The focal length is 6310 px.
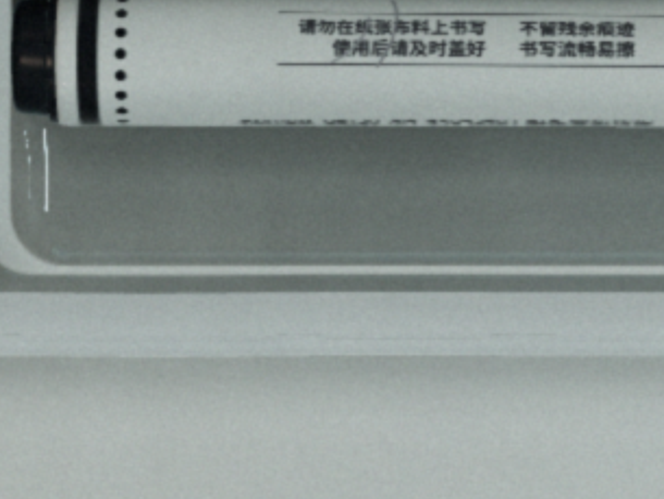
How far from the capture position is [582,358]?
71.2 cm

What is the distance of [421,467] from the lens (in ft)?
2.335

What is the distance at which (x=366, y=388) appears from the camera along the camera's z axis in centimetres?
71.3

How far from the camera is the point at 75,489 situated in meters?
0.712

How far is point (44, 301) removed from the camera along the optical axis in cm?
68.1

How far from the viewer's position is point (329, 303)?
2.232 ft
